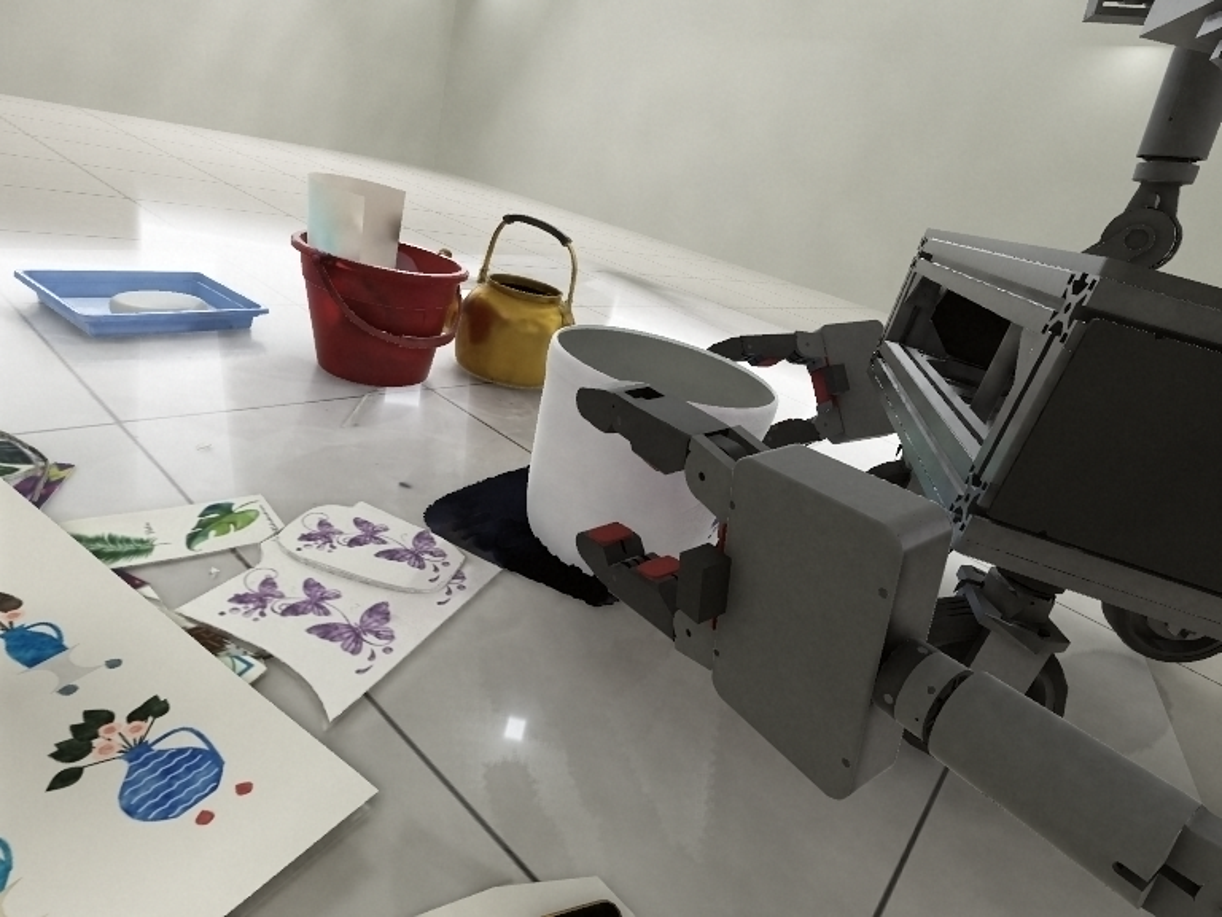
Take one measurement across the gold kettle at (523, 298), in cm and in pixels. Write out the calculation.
Physical size ≈ 27.3 cm
Edge pixels: (484, 378), (559, 229)
Size in pixels = √((559 − 484)² + (378 − 229)²) = 167 px
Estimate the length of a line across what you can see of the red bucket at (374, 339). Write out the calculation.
Physical size ≈ 21.9 cm
Edge pixels: (308, 303), (459, 323)
Size in pixels = √((459 − 308)² + (323 − 303)²) = 152 px
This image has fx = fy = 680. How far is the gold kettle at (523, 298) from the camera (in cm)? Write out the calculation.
Distance = focal length × physical size ÷ size in pixels = 680 × 27.3 ÷ 167 = 111.2 cm
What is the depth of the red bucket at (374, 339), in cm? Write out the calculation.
Distance = focal length × physical size ÷ size in pixels = 680 × 21.9 ÷ 152 = 98.0 cm
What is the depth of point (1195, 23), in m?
0.577
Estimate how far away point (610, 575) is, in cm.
55.5
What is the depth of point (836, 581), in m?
0.347
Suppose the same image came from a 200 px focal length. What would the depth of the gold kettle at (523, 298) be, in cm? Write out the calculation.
Distance = focal length × physical size ÷ size in pixels = 200 × 27.3 ÷ 167 = 32.7 cm
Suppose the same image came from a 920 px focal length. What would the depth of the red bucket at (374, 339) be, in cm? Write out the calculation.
Distance = focal length × physical size ÷ size in pixels = 920 × 21.9 ÷ 152 = 132.6 cm
